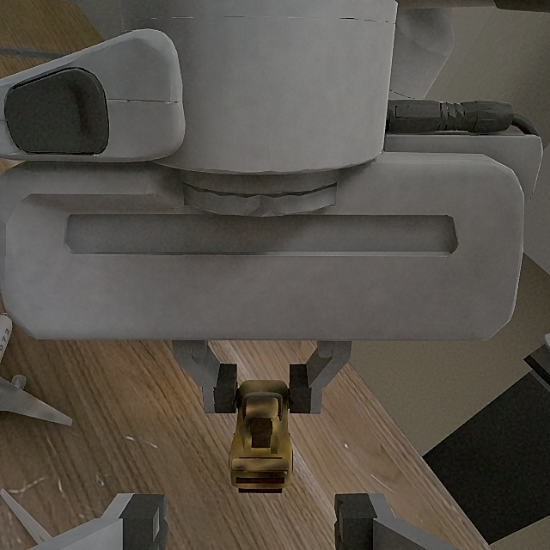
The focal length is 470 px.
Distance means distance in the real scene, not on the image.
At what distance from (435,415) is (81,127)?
5.654 ft

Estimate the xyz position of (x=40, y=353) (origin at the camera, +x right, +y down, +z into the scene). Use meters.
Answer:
(-0.181, 0.061, 0.362)

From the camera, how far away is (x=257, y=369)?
1.391 ft

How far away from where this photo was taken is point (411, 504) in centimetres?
38.4

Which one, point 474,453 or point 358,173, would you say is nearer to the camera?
point 358,173

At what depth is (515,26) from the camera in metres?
1.653

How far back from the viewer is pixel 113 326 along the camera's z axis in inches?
7.24

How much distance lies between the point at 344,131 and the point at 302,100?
0.055 feet

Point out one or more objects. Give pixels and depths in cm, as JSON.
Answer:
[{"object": "gold toy car", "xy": [269, 399], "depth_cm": 20.4}]

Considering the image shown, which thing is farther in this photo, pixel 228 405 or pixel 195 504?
pixel 195 504

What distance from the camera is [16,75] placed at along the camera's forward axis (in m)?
0.133

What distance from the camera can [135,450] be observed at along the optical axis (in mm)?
336

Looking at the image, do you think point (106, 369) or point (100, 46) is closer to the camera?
point (100, 46)

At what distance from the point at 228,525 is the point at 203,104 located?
294mm

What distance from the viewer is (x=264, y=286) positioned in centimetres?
17.7

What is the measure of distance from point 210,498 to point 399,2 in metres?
0.321

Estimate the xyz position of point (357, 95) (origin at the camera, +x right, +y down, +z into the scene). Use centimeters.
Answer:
(2.4, -5.1, 13.4)

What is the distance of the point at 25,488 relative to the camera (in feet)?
0.970
